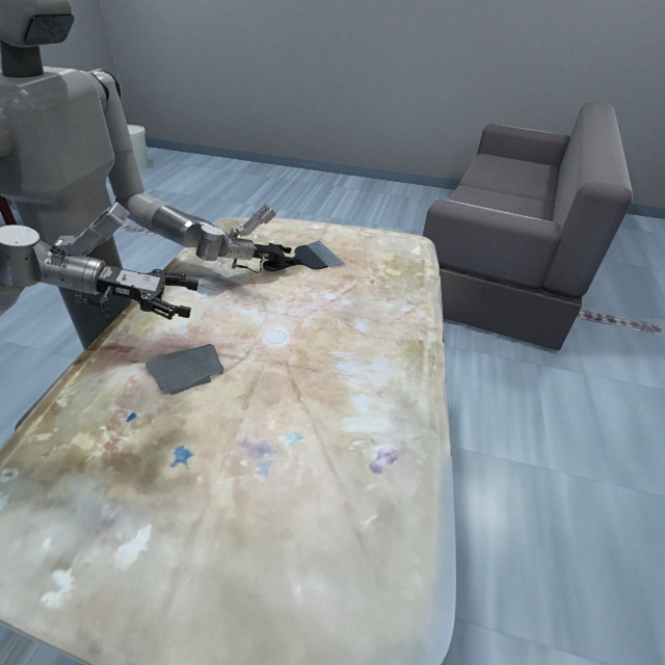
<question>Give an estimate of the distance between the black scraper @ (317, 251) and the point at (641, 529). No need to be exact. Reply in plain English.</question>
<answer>The distance is about 1.4 meters.</answer>
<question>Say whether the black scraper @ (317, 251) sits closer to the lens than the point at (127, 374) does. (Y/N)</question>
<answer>N.</answer>
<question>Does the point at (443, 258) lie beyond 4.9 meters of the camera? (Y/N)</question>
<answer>N.</answer>
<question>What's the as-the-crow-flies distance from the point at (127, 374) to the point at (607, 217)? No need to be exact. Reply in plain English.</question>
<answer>That's roughly 1.8 meters.</answer>
